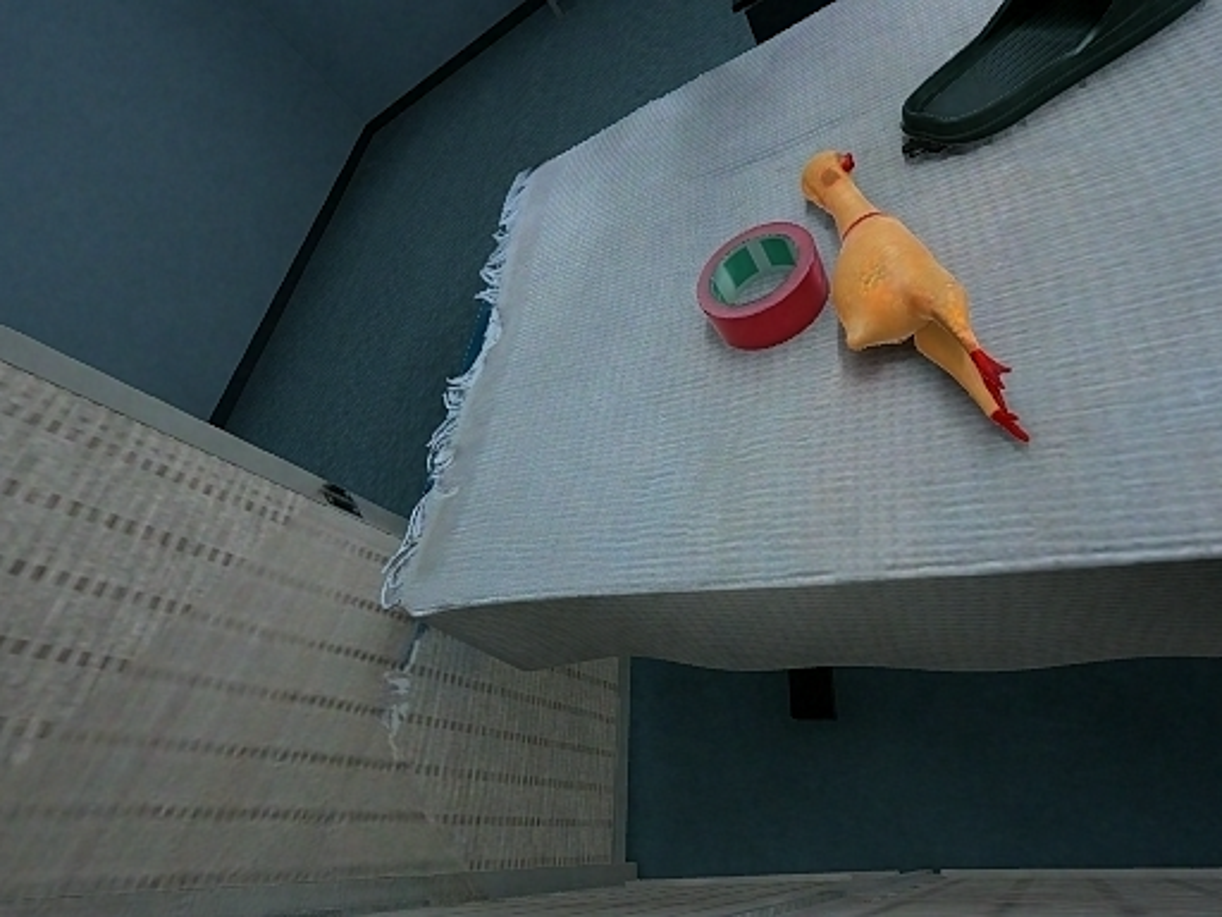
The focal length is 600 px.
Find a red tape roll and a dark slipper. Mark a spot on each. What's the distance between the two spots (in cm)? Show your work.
Red tape roll: at (714, 285), depth ≈ 52.1 cm
Dark slipper: at (1053, 32), depth ≈ 48.1 cm
Difference in the image plane ≈ 32.9 cm
Depth difference = 52.1 - 48.1 = 4.0 cm
Distance = √(difference in the image plane² + depth difference²) = √(32.9² + 4.0²) = 33.1 cm
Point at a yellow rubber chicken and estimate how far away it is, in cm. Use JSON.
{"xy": [877, 304], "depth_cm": 39.1}
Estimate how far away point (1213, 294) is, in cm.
34.0
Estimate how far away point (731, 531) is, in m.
0.43
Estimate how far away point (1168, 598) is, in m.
0.33
